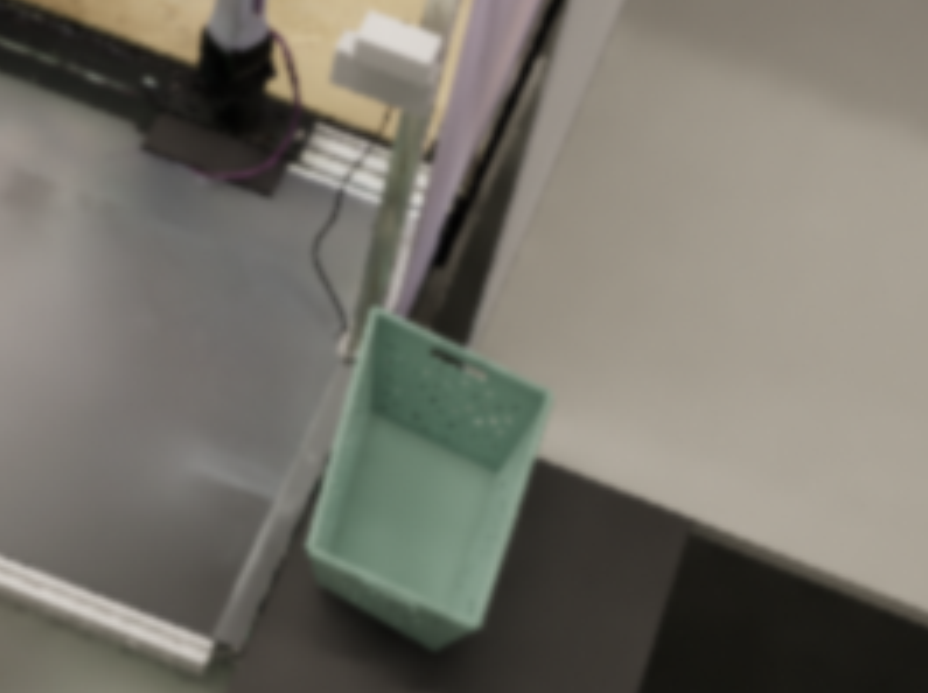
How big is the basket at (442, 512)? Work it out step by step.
Actual span ≈ 31.2 cm
Edges: (378, 615), (464, 347)
Span in the image = √((464 − 378)² + (615 − 347)²) = 281 px
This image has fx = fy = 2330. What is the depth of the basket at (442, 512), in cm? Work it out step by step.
Distance from the camera = focal length × actual span / span in the image = 2330 × 31.2 / 281 = 258.7 cm
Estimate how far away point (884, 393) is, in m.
2.942
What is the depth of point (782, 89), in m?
3.245
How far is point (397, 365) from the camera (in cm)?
271.9
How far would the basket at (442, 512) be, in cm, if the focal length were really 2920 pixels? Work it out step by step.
Distance from the camera = focal length × actual span / span in the image = 2920 × 31.2 / 281 = 324.2 cm
